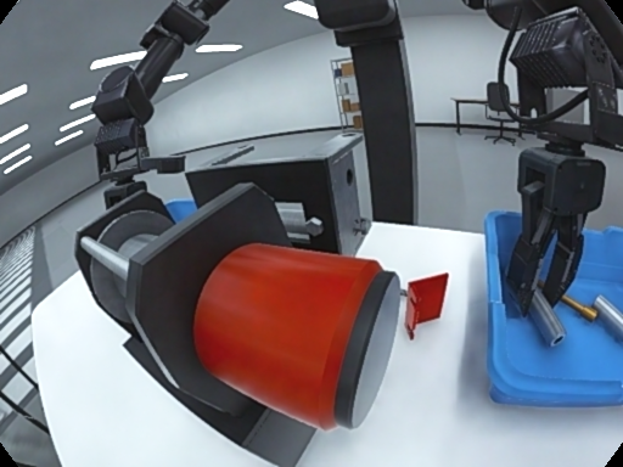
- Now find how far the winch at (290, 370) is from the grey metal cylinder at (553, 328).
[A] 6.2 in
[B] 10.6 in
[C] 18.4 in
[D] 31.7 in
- [B] 10.6 in
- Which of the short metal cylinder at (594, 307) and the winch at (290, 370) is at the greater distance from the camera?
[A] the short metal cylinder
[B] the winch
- [A] the short metal cylinder
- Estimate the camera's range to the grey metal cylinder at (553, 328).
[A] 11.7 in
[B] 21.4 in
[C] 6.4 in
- [C] 6.4 in
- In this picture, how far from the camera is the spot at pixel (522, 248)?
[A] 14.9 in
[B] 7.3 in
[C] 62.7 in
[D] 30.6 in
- [B] 7.3 in
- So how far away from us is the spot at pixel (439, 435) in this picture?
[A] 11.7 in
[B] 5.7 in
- [B] 5.7 in
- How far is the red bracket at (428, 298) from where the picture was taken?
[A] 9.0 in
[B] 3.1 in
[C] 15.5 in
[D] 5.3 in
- [A] 9.0 in
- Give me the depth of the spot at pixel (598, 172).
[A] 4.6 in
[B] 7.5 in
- [A] 4.6 in
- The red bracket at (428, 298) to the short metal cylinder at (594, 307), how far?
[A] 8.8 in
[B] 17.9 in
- [A] 8.8 in
